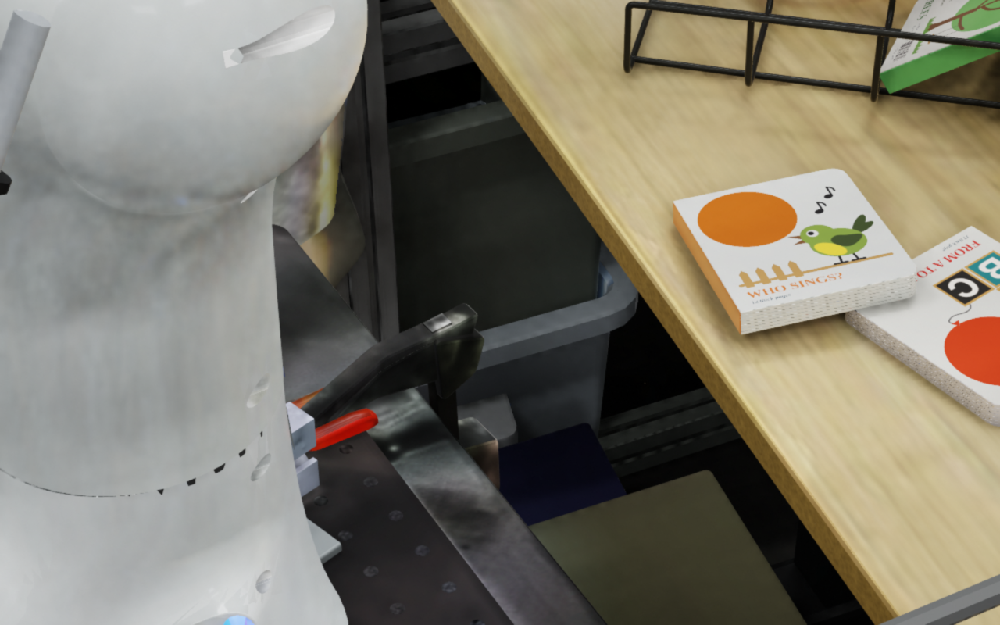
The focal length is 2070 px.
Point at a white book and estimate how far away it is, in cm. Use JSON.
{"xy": [750, 263], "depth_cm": 97.1}
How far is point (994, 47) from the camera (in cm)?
105.0
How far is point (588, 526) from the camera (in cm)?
164.3
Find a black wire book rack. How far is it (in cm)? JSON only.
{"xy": [753, 16], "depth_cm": 107.2}
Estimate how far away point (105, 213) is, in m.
0.560
